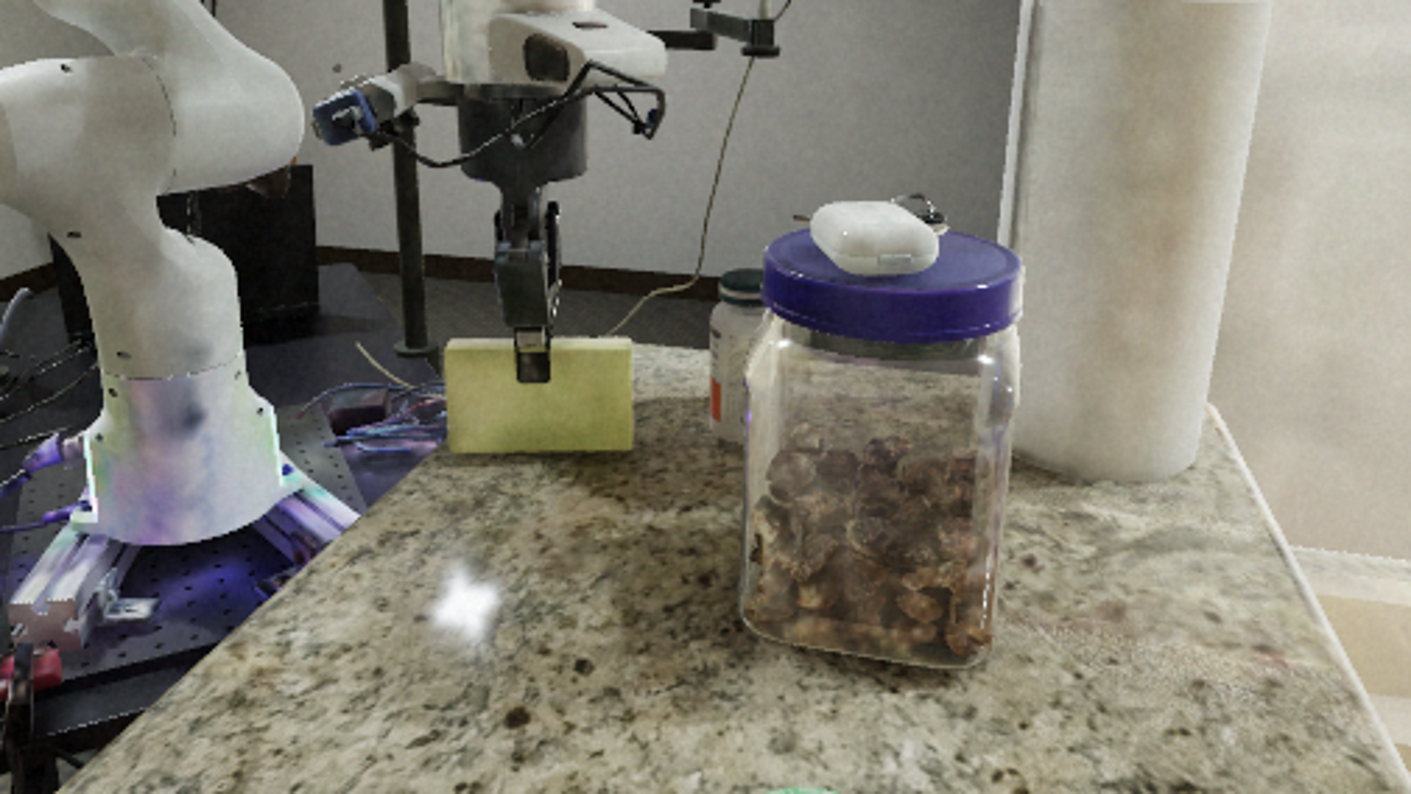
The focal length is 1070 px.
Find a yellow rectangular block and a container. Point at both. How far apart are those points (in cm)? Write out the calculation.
Yellow rectangular block: at (532, 420), depth ≈ 66.0 cm
Container: at (856, 434), depth ≈ 44.3 cm
Difference across the image ≈ 16.5 cm
Depth difference = 66.0 − 44.3 = 21.7 cm
Distance = √(difference across the image² + depth difference²) = √(16.5² + 21.7²) = 27.3 cm
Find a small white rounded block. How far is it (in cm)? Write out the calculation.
Position in the image: (859, 253)
Edge pixels: (813, 237), (935, 237)
Apparent size = 935 − 813 = 122 px
Real size ≈ 5.3 cm
Depth = focal length × real size ÷ apparent size = 1070 × 5.3 ÷ 122 = 46.5 cm
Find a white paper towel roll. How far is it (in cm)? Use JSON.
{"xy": [1141, 124], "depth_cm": 57.9}
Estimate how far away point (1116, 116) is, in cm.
58.4
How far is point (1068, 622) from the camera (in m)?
0.505
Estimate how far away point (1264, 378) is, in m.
1.877
